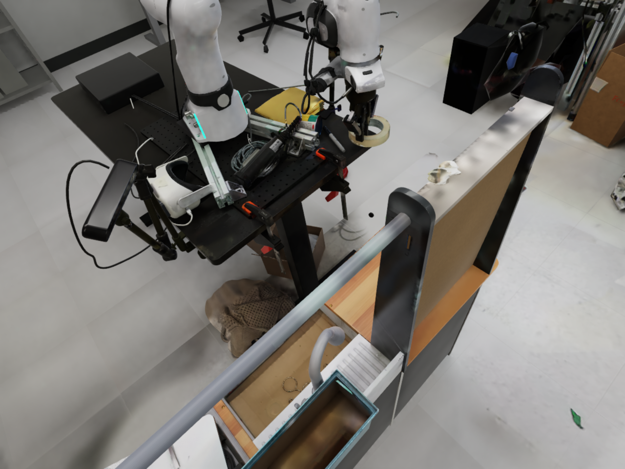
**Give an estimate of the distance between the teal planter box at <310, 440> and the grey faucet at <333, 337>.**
roughly 0.6 feet

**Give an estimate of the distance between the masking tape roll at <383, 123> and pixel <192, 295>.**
roughly 3.8 feet

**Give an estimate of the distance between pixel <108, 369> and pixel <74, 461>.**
roughly 1.1 feet

